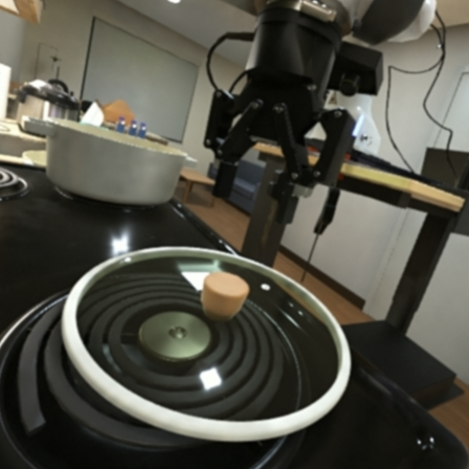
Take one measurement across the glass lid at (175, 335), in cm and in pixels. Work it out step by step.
Real size ~ 21.4 cm
Edges: (64, 308), (348, 379)
Apparent size = sqrt((348 - 64)**2 + (379 - 308)**2) = 293 px
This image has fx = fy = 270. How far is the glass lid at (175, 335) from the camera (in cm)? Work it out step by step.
Distance from the camera = focal length * real size / apparent size = 270 * 21.4 / 293 = 19.7 cm
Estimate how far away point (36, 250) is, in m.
0.294
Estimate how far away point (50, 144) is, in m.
0.450
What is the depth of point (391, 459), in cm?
18.1
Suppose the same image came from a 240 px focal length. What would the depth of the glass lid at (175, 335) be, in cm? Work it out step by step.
Distance from the camera = focal length * real size / apparent size = 240 * 21.4 / 293 = 17.5 cm
